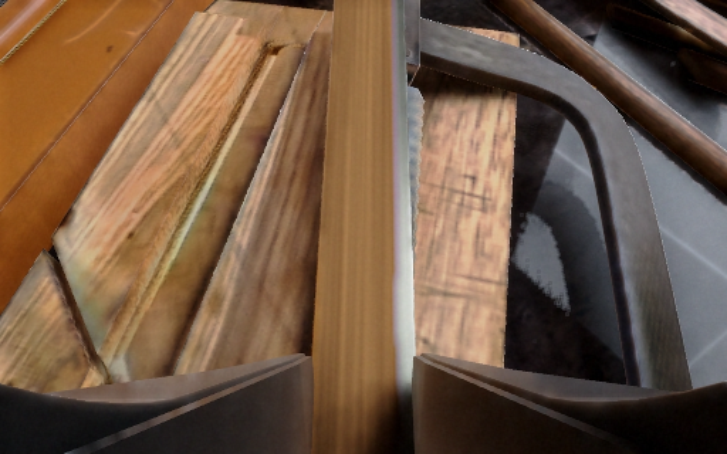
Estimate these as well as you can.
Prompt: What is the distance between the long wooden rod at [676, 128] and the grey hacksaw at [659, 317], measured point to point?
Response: 11.3 centimeters

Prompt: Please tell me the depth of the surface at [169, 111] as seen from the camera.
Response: 21.9 centimeters

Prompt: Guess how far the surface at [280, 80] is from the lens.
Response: 23.9 centimeters

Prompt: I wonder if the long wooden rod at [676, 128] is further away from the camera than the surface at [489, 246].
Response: yes

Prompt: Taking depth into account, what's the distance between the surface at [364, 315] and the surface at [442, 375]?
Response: 4.1 centimeters

